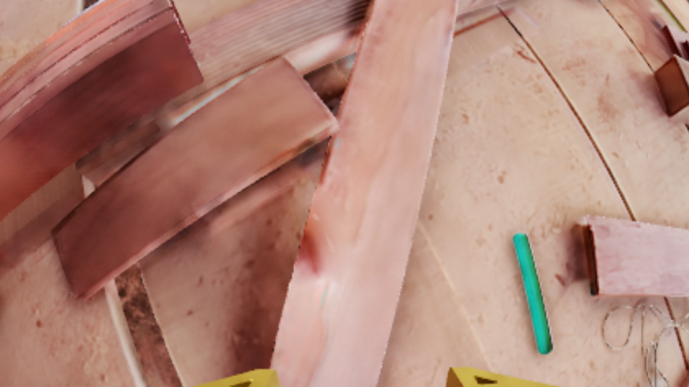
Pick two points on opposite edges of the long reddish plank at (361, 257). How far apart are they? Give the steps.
Real size ≈ 6.3 cm
Opposite edges: (300, 242), (405, 269)
Size in the image = √((405 − 300)² + (269 − 242)²) = 108 px
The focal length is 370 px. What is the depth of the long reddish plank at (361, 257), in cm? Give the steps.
Distance = focal length × real size / size in the image = 370 × 6.3 / 108 = 21.6 cm
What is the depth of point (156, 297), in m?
0.221
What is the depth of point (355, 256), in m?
0.214
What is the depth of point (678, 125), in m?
0.328
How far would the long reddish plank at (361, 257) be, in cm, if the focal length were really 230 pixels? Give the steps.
Distance = focal length × real size / size in the image = 230 × 6.3 / 108 = 13.4 cm
